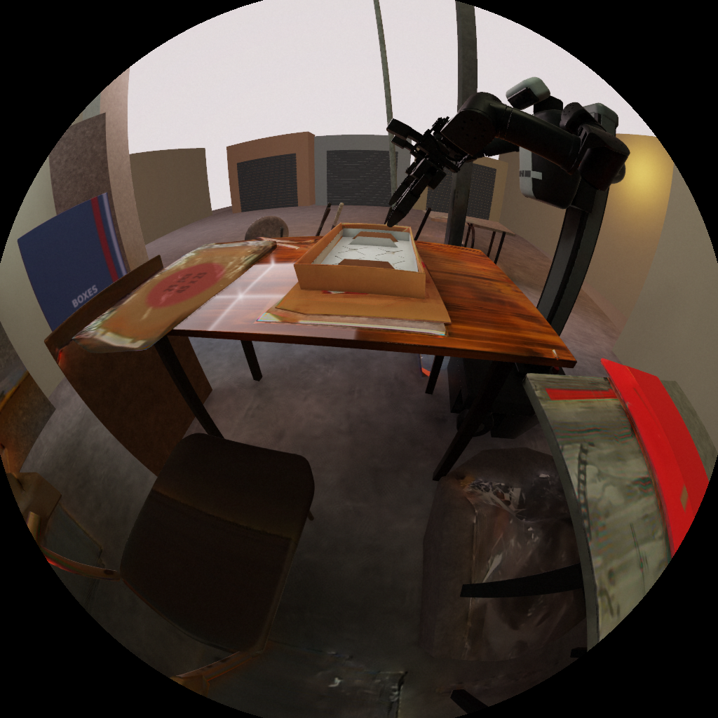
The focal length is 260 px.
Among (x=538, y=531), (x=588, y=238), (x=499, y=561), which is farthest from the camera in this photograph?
(x=588, y=238)

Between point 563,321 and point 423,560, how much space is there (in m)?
1.07

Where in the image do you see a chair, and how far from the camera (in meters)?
[229, 553], 0.367 meters

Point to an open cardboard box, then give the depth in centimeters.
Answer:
[381, 282], 49.4 centimeters

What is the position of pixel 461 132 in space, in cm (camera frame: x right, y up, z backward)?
(17.8, 39.2, -29.3)

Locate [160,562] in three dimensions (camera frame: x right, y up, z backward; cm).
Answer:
(-43.1, -44.3, -30.7)

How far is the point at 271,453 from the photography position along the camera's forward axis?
565 mm

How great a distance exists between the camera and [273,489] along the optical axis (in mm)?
495

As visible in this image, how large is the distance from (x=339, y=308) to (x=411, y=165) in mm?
571

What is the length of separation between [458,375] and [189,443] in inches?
43.02

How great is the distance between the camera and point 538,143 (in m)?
0.25

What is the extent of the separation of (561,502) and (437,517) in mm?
543

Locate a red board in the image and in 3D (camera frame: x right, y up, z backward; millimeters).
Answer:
[639,393], at (588, -73, -298)

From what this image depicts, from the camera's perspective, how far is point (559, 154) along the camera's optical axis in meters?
0.24

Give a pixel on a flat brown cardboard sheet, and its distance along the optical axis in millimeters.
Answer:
(313, 303), 480 millimeters

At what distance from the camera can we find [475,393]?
922 mm

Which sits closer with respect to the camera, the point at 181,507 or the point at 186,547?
the point at 186,547

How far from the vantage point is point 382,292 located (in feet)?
1.67

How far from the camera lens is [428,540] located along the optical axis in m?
0.69

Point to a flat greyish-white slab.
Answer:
(371, 322)

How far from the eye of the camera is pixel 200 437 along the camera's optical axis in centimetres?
57.5

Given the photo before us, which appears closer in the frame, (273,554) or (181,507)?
(273,554)
